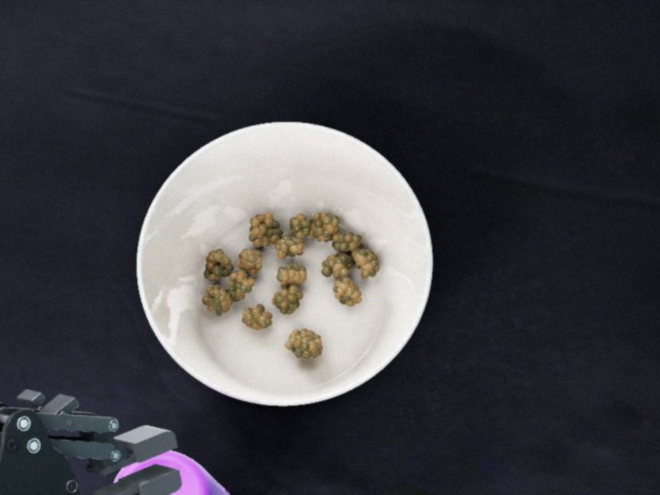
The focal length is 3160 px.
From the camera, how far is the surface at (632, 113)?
149 centimetres.

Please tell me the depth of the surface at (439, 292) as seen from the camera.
147 centimetres.

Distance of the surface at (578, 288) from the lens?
147 centimetres.

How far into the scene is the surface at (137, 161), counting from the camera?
150 centimetres.

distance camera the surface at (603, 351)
146 centimetres.

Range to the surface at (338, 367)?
145 centimetres.

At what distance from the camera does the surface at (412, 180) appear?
149 centimetres.

